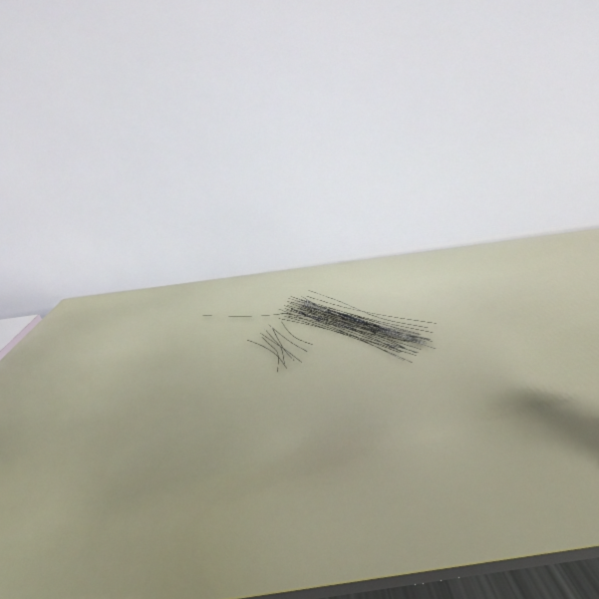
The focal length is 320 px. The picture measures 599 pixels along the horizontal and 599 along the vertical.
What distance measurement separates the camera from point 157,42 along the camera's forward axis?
551mm

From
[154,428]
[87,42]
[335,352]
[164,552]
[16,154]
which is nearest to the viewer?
[164,552]

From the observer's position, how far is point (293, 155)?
66.1cm

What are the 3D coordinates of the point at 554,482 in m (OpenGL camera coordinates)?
(0.246, -0.177, -0.313)

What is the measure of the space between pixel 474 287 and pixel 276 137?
1.592 feet

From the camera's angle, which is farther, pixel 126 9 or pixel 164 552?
pixel 126 9

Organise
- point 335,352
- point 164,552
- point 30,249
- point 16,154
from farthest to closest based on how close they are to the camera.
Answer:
point 30,249 → point 16,154 → point 335,352 → point 164,552

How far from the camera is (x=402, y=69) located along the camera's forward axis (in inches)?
23.90

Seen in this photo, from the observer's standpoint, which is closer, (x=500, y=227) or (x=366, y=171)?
(x=366, y=171)

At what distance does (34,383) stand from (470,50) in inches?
37.32

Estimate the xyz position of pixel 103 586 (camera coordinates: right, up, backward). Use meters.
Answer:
(-0.169, -0.247, -0.272)

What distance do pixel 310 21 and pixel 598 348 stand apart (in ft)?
2.238

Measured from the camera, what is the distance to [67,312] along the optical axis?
70.5 centimetres

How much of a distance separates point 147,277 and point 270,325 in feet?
1.197

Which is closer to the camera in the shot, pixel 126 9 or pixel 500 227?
pixel 126 9

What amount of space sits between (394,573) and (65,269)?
0.821 meters

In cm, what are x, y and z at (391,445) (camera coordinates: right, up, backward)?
(10.3, -16.4, -36.3)

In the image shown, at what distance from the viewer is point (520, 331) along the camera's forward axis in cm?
50.9

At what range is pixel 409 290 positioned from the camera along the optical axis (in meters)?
0.647

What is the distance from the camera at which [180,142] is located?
0.628 m

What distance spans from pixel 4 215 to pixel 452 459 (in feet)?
2.950

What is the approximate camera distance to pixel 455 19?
579mm

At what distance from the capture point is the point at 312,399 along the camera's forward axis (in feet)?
1.411
